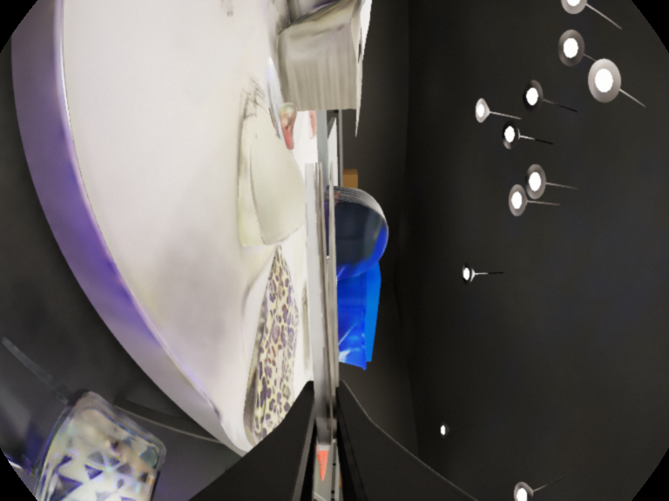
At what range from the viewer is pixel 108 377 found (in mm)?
625

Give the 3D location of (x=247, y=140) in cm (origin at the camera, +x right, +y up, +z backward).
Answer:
(-7.4, 9.4, -20.8)

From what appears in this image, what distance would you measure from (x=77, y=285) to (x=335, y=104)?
34.77 inches

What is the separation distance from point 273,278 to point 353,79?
276 millimetres

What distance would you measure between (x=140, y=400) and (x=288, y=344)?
94.0cm

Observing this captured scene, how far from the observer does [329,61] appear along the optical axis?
280mm

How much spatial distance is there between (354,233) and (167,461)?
4.475ft

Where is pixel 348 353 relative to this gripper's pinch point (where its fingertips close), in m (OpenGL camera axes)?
(0.070, -0.453, -1.158)

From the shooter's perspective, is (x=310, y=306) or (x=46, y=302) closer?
(x=310, y=306)

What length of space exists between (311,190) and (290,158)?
214mm

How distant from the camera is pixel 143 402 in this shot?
2.542 ft

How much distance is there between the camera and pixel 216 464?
1215mm

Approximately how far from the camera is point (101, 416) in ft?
0.779

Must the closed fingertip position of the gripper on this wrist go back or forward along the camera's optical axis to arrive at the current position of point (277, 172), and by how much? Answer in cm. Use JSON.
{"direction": "forward", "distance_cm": 17.3}

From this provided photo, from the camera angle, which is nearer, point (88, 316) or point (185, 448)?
point (88, 316)

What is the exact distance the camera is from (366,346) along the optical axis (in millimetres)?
1758

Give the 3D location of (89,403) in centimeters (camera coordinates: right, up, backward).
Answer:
(-35.2, -22.0, -22.3)

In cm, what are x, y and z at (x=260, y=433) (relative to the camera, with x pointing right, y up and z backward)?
(-6.9, -17.0, -20.2)

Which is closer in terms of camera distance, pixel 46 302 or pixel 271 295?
pixel 271 295

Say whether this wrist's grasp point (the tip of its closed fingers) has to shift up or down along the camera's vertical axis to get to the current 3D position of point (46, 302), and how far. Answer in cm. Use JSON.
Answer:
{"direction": "down", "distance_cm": 8.8}

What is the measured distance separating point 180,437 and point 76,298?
35.36 inches

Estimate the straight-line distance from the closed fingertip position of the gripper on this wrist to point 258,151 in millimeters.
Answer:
204

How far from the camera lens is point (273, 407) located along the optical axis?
244 mm

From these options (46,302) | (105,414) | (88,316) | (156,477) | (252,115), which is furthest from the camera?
(88,316)

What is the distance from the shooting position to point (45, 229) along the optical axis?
1.406ft

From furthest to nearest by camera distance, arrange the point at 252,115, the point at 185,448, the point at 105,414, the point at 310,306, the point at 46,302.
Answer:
the point at 185,448 → the point at 46,302 → the point at 105,414 → the point at 252,115 → the point at 310,306

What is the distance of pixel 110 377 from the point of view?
2.074 ft
